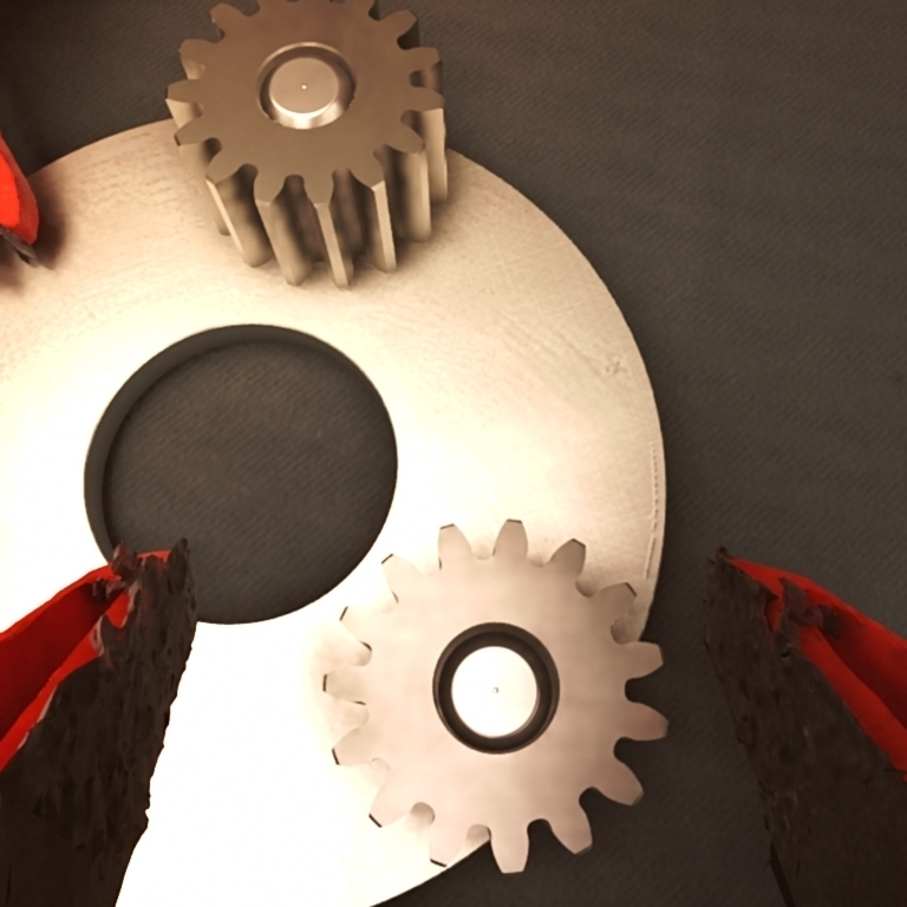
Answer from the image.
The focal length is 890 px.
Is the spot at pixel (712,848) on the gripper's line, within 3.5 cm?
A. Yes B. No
B
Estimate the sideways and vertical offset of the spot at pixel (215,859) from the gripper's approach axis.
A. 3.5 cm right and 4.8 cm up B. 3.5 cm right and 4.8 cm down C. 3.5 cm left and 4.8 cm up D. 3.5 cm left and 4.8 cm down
D
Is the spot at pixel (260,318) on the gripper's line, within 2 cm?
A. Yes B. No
B
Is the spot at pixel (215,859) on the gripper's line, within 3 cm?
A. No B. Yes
A
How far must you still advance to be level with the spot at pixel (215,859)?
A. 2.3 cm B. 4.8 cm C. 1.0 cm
C
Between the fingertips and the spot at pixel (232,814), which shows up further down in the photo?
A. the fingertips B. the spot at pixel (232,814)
B
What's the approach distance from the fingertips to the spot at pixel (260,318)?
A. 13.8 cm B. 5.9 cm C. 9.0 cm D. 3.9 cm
B
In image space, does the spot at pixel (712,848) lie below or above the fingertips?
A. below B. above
A
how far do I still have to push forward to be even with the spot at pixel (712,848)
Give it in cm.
1.7 cm
